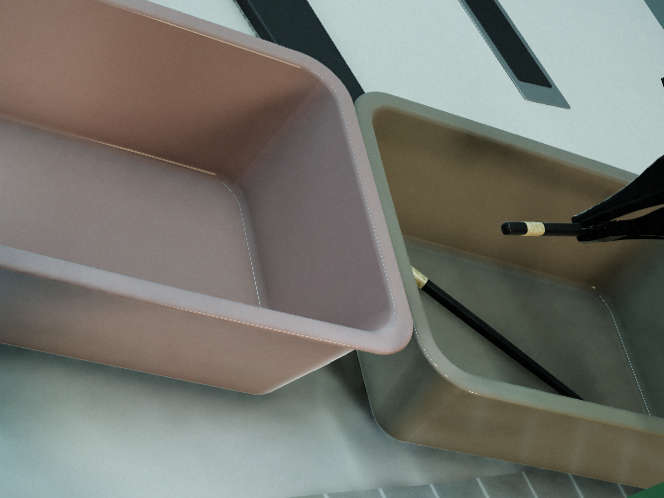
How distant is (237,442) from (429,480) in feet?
0.424

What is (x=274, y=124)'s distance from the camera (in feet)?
3.311

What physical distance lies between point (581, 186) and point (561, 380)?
0.131 m

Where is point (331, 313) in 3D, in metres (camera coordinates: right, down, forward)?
(-0.001, 0.036, 0.924)

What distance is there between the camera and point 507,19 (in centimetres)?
138.3

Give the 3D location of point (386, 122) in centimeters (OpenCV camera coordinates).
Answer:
(3.4, -7.8, 102.7)

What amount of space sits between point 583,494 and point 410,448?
0.427 ft

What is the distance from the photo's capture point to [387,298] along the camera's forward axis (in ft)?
2.937

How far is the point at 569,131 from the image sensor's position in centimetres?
132.0

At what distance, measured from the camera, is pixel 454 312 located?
3.503 feet

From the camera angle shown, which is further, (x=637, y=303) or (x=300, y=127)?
(x=637, y=303)

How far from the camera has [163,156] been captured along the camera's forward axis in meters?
1.000

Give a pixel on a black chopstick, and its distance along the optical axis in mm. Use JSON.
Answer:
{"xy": [564, 227], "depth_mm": 970}

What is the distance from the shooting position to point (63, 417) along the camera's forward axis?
2.758 ft

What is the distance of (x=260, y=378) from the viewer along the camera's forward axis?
35.51 inches

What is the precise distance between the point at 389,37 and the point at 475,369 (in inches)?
12.79

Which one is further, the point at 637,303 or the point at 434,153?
the point at 637,303

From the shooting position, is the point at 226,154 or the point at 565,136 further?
the point at 565,136
